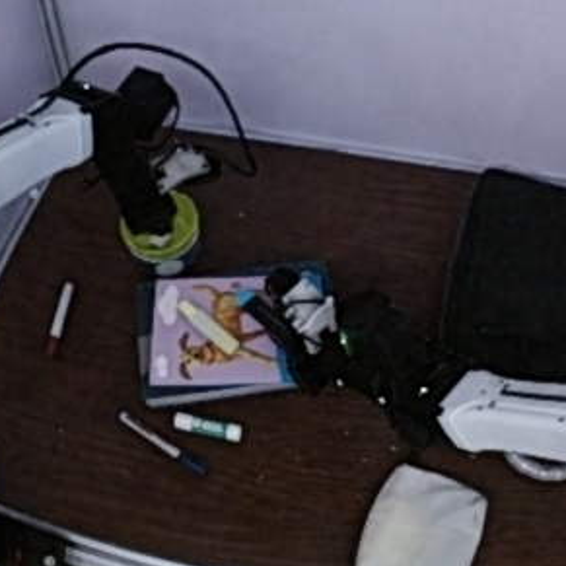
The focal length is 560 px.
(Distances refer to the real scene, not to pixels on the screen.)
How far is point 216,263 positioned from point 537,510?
1.870 feet

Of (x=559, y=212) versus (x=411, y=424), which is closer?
(x=411, y=424)

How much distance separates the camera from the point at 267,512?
65.5 cm

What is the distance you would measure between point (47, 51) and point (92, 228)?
0.362m

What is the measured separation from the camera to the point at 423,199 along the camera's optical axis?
917 mm

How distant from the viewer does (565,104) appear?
0.824 metres

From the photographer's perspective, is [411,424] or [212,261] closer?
[411,424]

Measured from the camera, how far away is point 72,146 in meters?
0.498

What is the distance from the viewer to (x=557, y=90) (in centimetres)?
80.5

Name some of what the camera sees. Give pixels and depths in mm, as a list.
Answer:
- white pouch (436, 522): 594 mm
- hardcover book (146, 327): 753 mm

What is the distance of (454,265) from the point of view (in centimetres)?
75.6

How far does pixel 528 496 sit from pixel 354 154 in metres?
0.637

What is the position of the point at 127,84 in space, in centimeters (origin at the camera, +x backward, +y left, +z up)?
(-59.7, 18.4, 21.5)

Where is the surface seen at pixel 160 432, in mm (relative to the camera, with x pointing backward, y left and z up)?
(-711, 164, -196)

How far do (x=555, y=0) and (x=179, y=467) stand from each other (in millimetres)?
832

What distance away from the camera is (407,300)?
31.97 inches

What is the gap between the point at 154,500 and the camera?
663 millimetres
